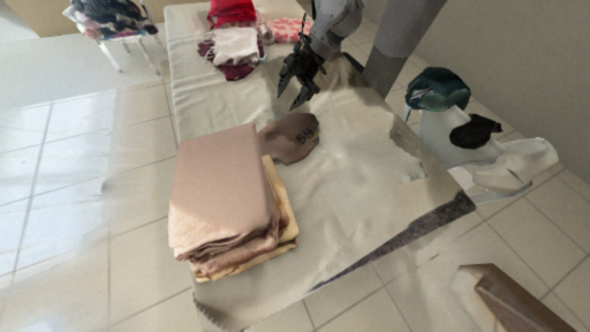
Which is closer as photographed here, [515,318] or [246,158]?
[246,158]

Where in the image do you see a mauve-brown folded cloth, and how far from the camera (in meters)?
(214, 208), 0.299 meters

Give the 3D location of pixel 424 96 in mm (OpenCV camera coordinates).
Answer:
(367, -198, 547)

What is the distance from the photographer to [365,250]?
47.7cm

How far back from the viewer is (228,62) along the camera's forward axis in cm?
79.4

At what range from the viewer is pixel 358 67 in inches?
57.85

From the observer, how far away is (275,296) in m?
0.417

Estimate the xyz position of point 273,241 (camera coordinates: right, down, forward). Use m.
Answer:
(-0.037, 0.133, 0.340)

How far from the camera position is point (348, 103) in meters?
0.754

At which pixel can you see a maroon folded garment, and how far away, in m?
(232,75), 0.771 m

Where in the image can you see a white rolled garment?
[514, 166]

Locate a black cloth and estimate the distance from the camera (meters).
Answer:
(475, 134), 0.476 meters

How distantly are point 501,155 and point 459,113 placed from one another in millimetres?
138

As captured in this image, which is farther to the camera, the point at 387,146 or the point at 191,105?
the point at 191,105

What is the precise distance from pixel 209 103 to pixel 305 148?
40.3 cm

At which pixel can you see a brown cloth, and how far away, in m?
(303, 137), 0.614 m

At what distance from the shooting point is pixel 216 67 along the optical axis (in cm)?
80.3

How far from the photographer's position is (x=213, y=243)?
286 millimetres

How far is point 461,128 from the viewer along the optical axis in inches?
19.61

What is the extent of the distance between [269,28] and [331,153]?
0.729 m

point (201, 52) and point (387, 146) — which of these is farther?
point (201, 52)

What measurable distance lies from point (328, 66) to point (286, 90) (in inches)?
10.33

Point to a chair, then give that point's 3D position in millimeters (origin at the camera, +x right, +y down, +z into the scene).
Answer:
(138, 42), at (-1349, -1070, 1668)
